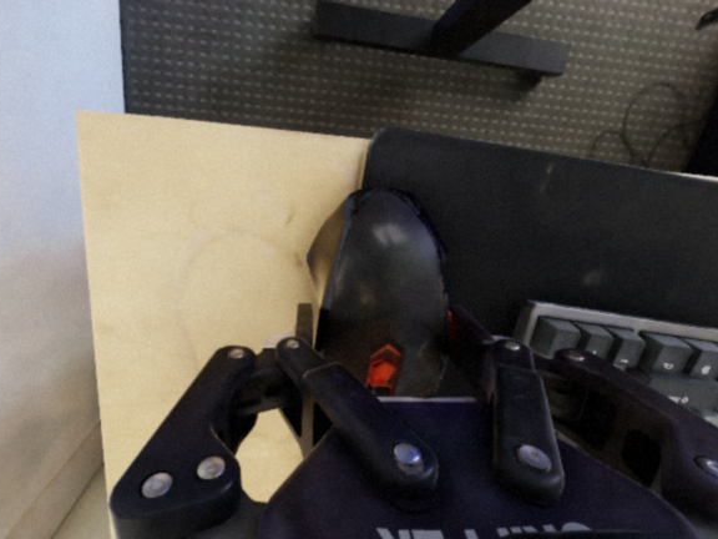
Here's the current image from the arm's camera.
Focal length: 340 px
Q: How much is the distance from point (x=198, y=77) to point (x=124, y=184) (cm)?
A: 81.1
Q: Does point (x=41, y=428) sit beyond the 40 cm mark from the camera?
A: yes
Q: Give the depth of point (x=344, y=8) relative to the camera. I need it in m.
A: 0.745
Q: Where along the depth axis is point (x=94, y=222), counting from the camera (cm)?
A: 15.8
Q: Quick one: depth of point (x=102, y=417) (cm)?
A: 18.6
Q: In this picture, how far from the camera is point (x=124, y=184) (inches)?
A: 6.1
